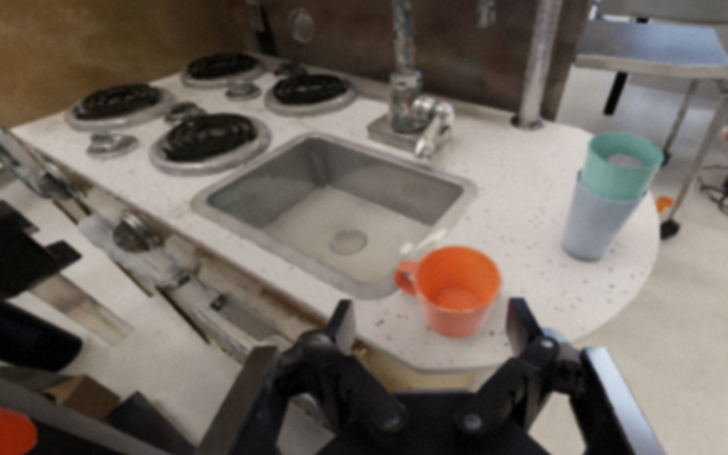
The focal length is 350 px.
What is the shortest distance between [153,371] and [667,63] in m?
1.438

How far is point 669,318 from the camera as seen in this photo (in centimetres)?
73.8

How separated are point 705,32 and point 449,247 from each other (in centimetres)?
131.4

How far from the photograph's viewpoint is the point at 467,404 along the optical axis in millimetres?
100

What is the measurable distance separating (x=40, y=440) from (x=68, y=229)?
1244 mm

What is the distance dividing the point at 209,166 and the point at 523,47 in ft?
1.280

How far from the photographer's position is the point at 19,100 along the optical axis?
0.583 metres

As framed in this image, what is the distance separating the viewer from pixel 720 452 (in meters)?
0.511

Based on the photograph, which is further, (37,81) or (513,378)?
(37,81)

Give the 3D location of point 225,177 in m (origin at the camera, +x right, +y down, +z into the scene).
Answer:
(-0.140, -0.048, 0.422)

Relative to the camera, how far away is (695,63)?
74.7 centimetres

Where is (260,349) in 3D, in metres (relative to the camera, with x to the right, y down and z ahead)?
(-0.040, 0.053, 0.150)

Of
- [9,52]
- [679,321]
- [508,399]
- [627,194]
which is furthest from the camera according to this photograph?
[679,321]

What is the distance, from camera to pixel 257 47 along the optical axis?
2.484 feet

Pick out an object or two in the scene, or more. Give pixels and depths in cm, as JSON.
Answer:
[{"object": "blue cup", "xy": [581, 234], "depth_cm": 23.9}, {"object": "orange cup", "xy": [455, 283], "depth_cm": 25.0}, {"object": "sink basin", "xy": [296, 199], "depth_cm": 48.2}, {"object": "teal cup", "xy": [626, 177], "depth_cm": 19.5}, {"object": "tap lever", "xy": [435, 119], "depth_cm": 37.9}]

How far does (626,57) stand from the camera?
819 mm

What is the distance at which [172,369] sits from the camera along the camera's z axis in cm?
89.9

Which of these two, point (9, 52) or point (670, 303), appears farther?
point (670, 303)
